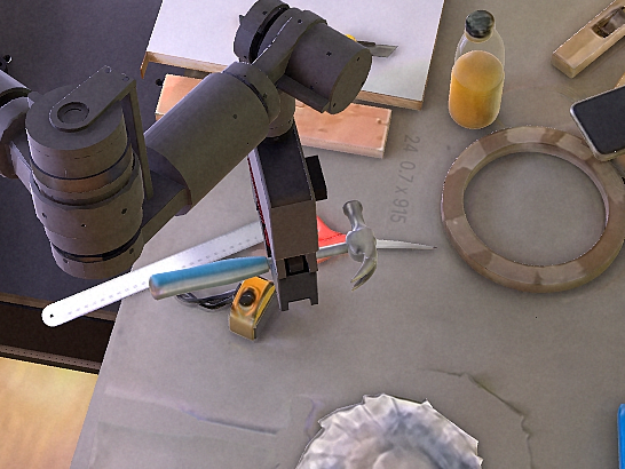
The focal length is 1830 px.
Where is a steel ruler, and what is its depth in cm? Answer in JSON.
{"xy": [77, 302], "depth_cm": 209.1}
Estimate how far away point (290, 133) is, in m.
1.744
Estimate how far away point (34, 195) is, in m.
1.400
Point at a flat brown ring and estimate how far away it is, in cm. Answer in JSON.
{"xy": [492, 142], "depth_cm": 215.6}
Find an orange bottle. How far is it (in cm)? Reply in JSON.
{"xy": [485, 86], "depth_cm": 211.5}
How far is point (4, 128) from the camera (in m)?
1.442
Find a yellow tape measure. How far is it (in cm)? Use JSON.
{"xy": [260, 300], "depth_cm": 201.5}
